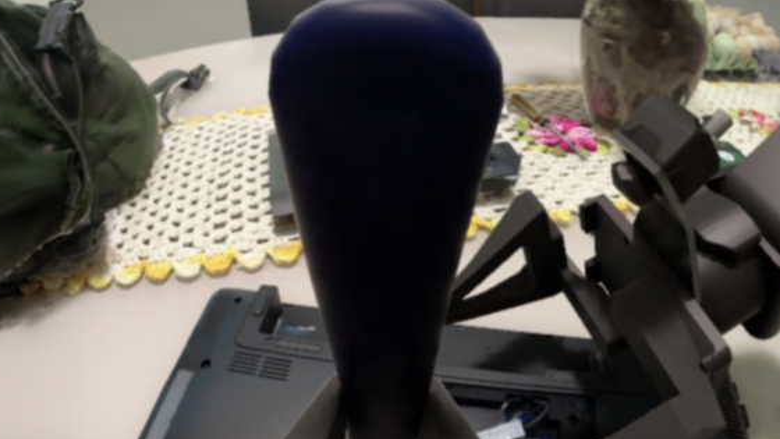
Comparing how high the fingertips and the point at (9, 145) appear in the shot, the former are lower.
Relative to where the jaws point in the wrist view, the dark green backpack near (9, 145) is 0.4 inches up.
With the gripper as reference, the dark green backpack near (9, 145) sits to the left.
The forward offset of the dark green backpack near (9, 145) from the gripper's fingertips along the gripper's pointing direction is 7.6 inches.
